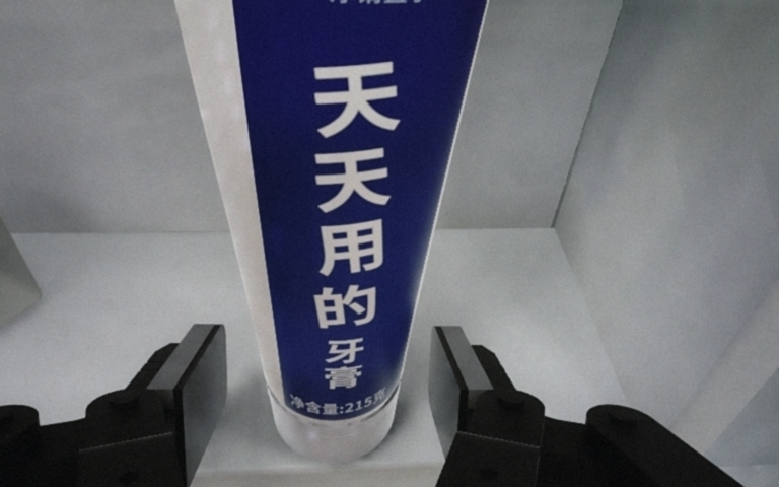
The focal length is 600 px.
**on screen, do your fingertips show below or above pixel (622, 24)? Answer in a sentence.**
In the photo, the fingertips are below pixel (622, 24).

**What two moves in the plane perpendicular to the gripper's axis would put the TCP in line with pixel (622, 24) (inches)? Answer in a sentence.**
The in-plane displacement from the gripper axis to pixel (622, 24) amounts to 3.4 inches right and 3.4 inches up.

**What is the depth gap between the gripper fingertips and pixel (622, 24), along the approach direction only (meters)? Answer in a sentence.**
The fingertips would draw level with pixel (622, 24) after a forward move of 0.042 meters.

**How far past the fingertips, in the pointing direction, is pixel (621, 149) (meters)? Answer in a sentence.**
The approach depth from the fingertips to pixel (621, 149) is about 0.035 meters.

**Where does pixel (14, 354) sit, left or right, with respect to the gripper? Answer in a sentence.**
Measured against the claw, pixel (14, 354) lies left.

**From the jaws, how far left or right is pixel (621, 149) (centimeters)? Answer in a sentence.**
Centering the tool tip on pixel (621, 149) calls for a sideways translation of 8.6 centimeters right.

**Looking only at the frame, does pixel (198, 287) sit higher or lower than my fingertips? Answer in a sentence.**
In the frame, pixel (198, 287) appears higher than the fingertips.

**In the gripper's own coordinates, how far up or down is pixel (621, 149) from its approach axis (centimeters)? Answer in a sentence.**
For the arm to point straight at pixel (621, 149), its up/down shift in the gripper frame is 5.0 centimeters up.

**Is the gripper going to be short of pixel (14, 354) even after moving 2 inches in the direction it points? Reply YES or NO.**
NO

